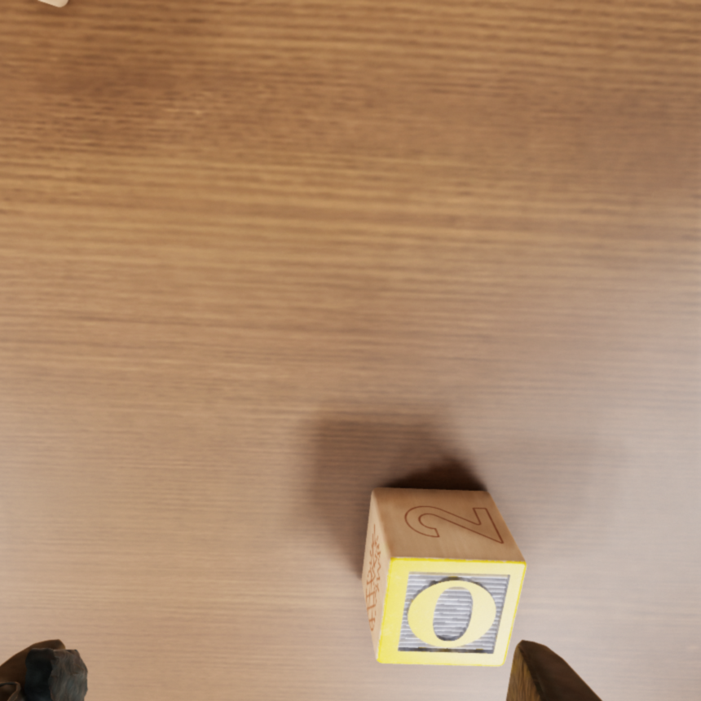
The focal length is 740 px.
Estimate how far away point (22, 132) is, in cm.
15.0
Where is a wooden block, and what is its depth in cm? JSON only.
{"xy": [422, 556], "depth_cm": 15.9}
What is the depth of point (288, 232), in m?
0.16
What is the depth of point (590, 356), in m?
0.17
